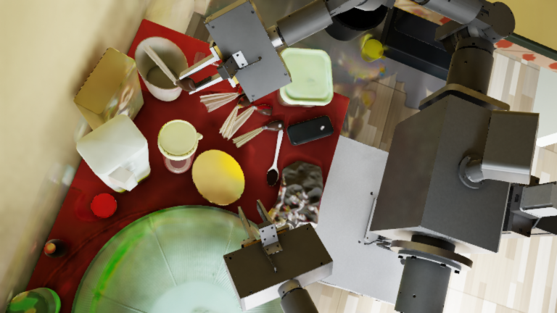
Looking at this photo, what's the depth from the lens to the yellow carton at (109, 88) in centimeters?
89.5

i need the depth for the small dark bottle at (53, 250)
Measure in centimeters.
97.9

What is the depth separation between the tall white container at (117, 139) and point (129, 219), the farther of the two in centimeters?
29.5

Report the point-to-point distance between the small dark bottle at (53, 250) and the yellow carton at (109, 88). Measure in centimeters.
36.9

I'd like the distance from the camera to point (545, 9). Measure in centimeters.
161.1

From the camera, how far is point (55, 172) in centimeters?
95.6

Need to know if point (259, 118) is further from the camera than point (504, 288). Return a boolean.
False

